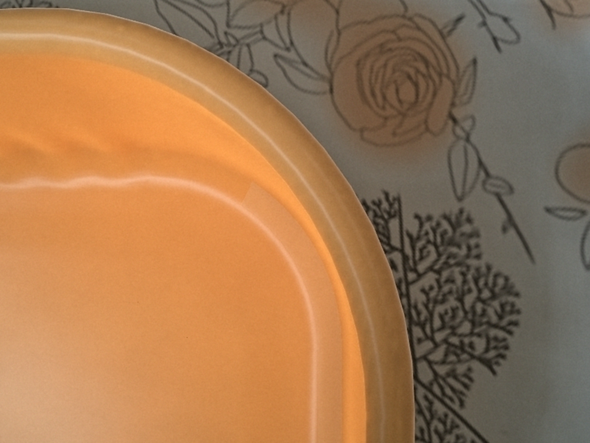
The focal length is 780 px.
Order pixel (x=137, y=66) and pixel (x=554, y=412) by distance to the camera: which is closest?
Pixel (x=137, y=66).
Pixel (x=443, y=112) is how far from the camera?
0.160m.
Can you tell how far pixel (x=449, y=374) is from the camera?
0.160m.
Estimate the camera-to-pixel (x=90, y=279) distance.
0.167m.
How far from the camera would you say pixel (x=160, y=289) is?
0.165m.
